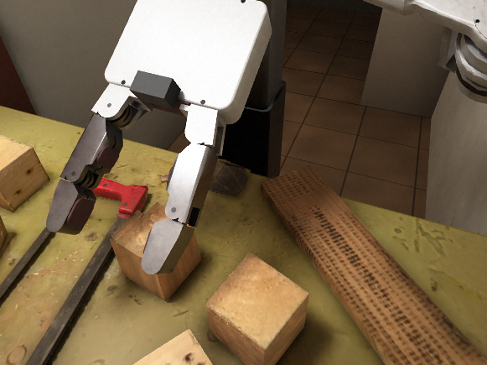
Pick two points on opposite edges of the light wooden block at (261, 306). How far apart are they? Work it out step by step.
Physical size ≈ 10.2 cm
Endpoints: (229, 348), (285, 276)
Size in pixels = √((285 − 229)² + (348 − 276)²) = 91 px
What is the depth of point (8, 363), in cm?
41.6
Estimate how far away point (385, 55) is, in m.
1.951
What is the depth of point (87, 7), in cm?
122.6
